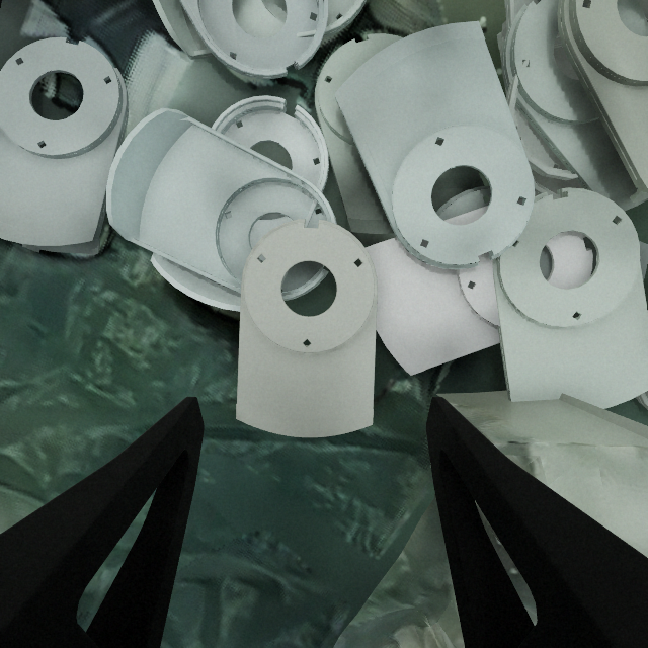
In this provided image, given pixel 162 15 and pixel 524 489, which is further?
pixel 162 15

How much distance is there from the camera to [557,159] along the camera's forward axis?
16.6 cm

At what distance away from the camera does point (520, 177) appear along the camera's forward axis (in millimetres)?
149

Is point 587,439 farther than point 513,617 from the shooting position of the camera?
Yes

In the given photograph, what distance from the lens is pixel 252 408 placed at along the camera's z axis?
171 mm

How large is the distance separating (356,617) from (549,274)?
163 mm

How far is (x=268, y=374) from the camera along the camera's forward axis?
0.553 ft

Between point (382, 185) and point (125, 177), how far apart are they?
0.10 m

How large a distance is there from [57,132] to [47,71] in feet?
0.09

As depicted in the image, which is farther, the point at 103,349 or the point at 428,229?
the point at 103,349

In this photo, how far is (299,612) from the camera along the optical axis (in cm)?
19.1

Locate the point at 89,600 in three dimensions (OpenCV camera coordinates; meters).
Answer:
(-0.100, 0.118, 0.176)

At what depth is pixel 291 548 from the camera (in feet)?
0.62

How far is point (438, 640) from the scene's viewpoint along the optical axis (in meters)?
0.17

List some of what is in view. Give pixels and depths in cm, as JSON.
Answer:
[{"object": "flat rounded plate", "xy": [267, 401], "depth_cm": 17.1}, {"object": "white plastic component", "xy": [178, 217], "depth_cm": 17.3}]

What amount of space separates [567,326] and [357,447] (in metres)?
0.10

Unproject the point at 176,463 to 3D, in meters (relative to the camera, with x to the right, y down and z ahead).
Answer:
(-0.040, 0.038, 0.112)

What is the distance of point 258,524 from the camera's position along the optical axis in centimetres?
18.9
